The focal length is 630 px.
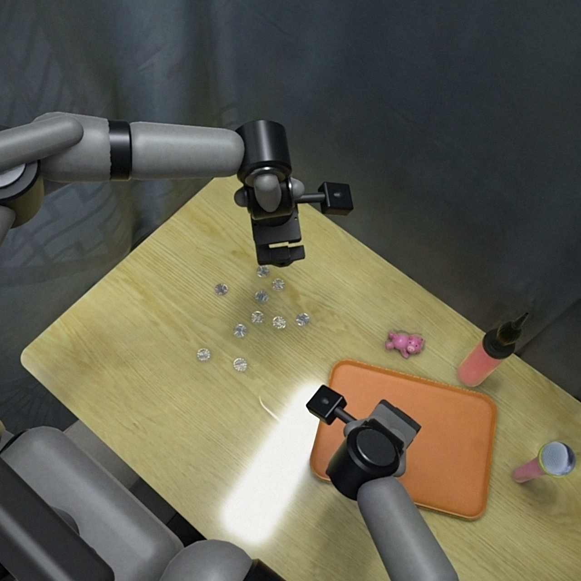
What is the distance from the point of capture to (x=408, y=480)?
3.496 feet

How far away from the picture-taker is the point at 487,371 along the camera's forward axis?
1.06 meters

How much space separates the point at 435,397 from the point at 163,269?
56.1cm

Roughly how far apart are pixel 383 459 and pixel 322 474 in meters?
0.42

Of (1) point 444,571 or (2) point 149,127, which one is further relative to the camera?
(2) point 149,127

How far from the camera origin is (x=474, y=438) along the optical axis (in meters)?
1.10

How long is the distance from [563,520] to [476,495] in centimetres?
14.7

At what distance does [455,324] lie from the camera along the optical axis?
1.19m

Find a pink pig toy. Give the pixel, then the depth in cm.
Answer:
(400,342), 114.9 cm

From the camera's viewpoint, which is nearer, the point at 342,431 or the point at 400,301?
the point at 342,431

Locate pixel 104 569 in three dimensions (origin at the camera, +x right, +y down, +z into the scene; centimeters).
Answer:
(-12.8, 19.2, 43.6)

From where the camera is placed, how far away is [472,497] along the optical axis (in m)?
1.06

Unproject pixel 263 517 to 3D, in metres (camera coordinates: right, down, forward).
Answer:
(-0.045, 0.371, 1.034)

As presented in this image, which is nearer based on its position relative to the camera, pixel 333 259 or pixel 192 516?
pixel 192 516

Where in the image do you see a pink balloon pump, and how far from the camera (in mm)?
[472,366], 1075 mm

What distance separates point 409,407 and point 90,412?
0.56 m

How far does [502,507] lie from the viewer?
1.05 meters

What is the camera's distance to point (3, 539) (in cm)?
42.5

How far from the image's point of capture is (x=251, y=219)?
877 mm

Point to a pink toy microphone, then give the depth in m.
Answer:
(556, 453), 0.920 m
